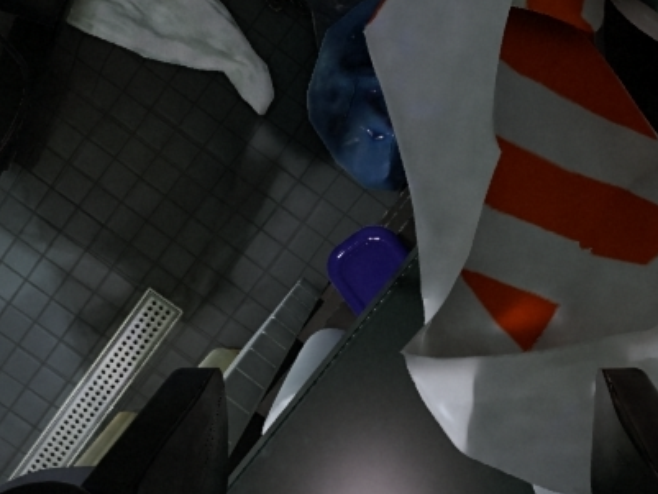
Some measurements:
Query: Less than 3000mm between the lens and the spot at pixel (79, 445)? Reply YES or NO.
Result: YES
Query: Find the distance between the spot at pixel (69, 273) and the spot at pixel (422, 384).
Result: That's roughly 1257mm.
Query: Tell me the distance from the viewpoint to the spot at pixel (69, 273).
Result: About 1384mm from the camera.
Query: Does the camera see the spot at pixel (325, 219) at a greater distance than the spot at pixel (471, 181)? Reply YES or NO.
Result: YES
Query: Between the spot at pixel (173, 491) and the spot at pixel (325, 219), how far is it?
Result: 1230mm or so.
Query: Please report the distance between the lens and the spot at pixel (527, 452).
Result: The spot at pixel (527, 452) sits about 193mm away.
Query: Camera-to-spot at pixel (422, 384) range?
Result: Roughly 210mm.
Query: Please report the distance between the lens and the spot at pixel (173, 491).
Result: About 98mm.
